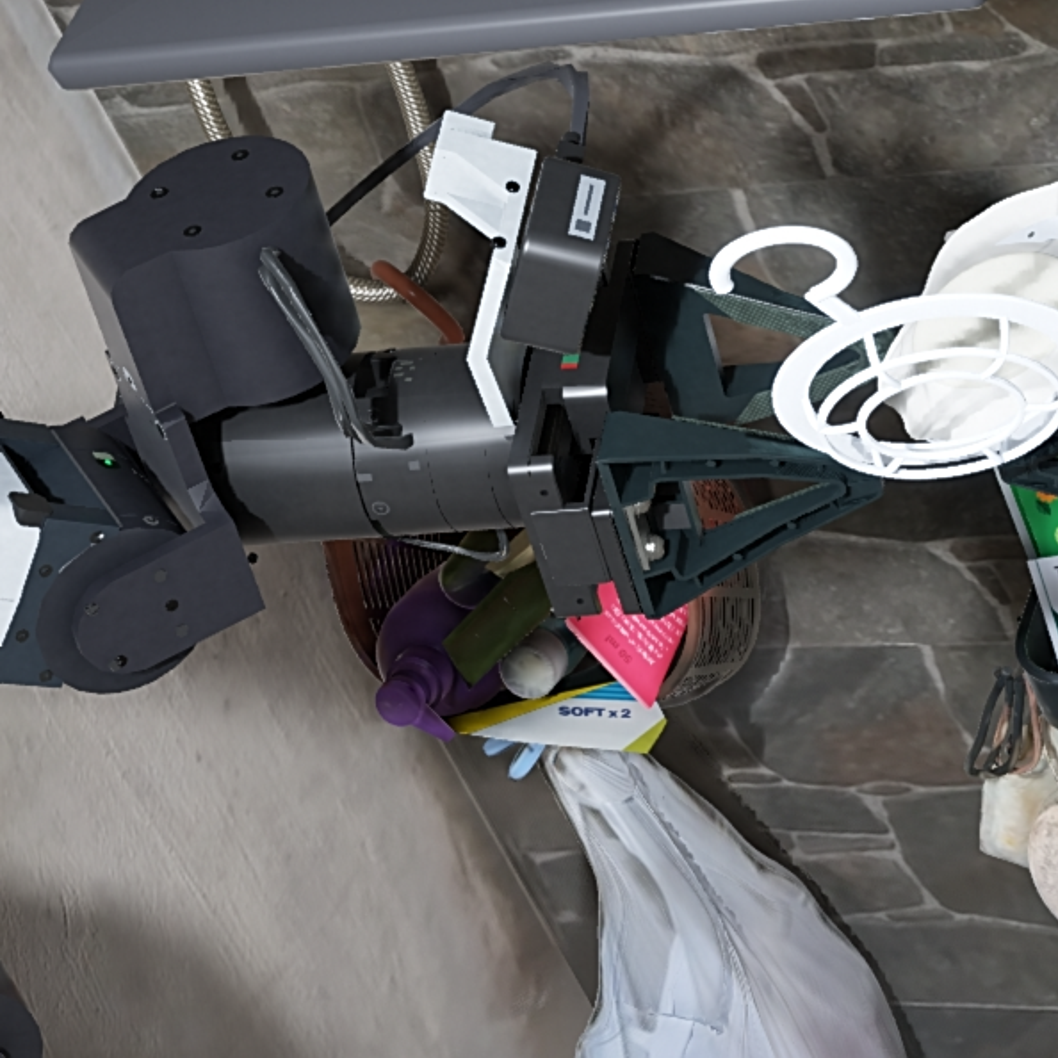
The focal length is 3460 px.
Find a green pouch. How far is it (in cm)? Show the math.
Position in the image: (478, 652)
Edges: (479, 602), (520, 642)
Size in the image = sqrt((520 - 479)**2 + (642 - 602)**2) = 57 px
Real size ~ 2.6 cm
Distance from the camera = focal length * real size / size in the image = 3460 * 2.6 / 57 = 157.8 cm
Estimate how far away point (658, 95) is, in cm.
146.8
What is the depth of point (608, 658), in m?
1.530
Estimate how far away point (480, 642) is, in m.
1.544
